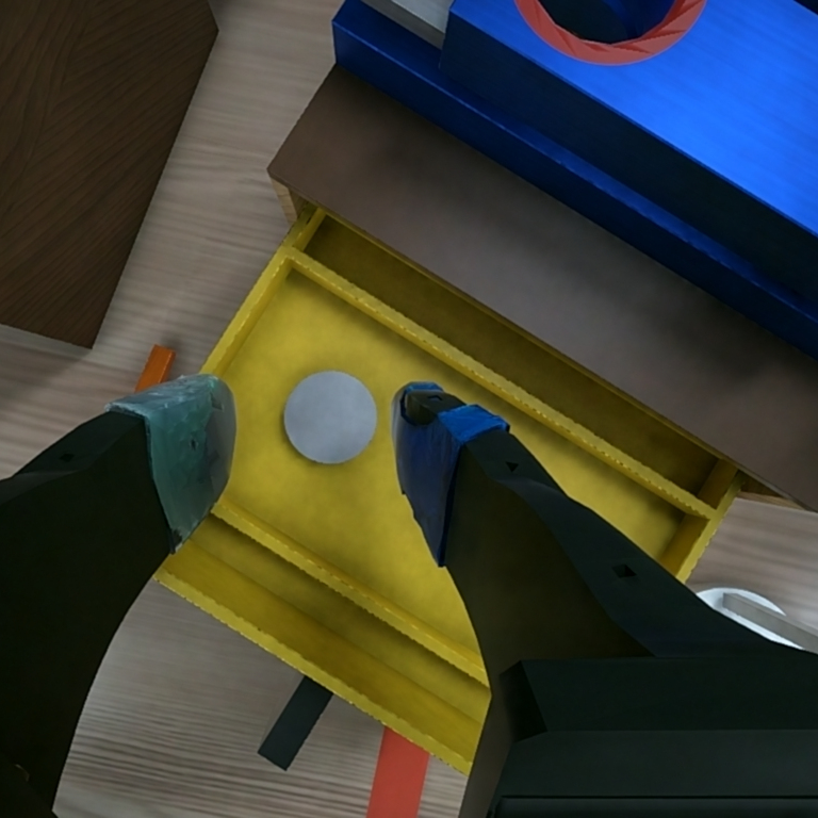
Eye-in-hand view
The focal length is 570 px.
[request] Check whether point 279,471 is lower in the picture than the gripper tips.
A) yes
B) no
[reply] A)
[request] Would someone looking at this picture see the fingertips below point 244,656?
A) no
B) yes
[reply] A)
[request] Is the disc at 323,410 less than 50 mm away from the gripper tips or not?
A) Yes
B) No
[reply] A)
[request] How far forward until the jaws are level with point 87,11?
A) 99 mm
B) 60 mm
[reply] A)
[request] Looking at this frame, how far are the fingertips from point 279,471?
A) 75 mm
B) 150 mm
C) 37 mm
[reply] C)
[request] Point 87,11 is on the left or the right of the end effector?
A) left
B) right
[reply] A)
